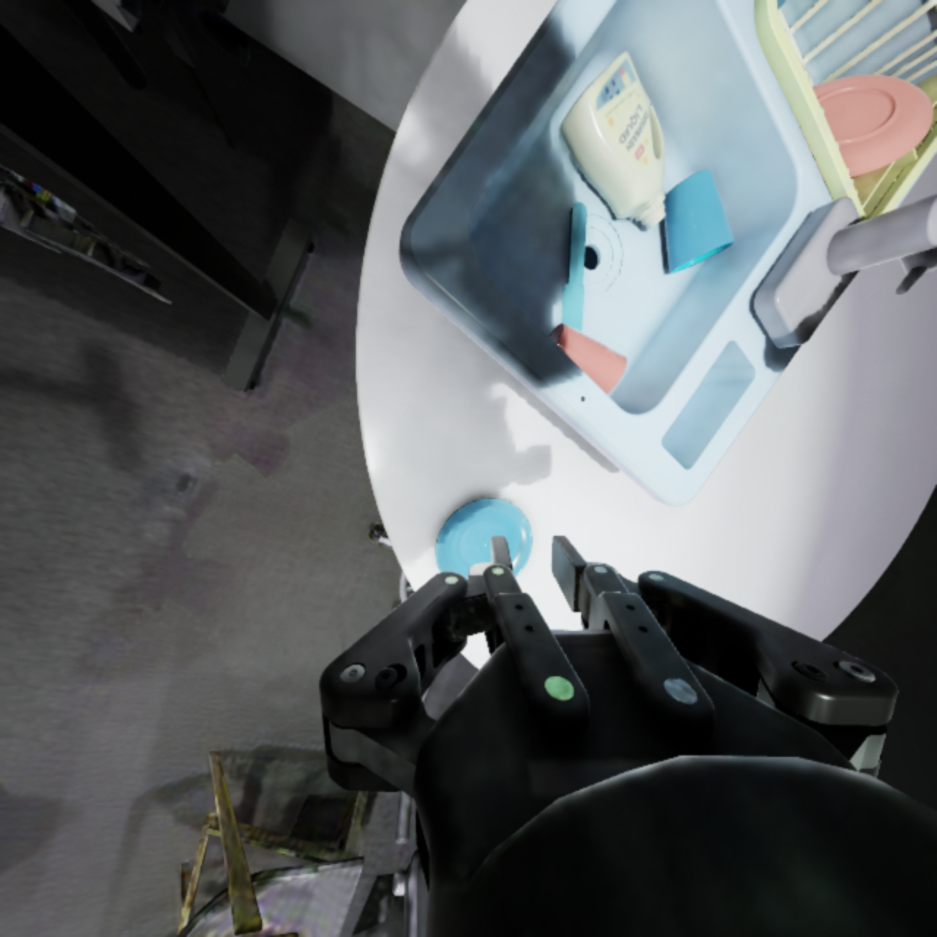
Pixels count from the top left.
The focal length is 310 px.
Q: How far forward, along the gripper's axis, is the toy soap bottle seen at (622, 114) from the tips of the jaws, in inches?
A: 3.1
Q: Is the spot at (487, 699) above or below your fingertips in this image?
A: below
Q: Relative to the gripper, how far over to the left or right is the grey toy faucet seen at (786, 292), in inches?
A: 6.9 to the right
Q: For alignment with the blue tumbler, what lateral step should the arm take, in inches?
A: 5.2 to the right
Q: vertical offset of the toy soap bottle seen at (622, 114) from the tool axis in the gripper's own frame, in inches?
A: 10.4 up
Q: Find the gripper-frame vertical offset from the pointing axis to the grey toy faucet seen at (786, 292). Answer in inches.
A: 6.0 up
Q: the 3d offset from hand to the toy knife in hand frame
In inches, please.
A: 2.0 to the right / 6.4 up / 4.0 forward
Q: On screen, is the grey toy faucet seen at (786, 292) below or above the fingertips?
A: above
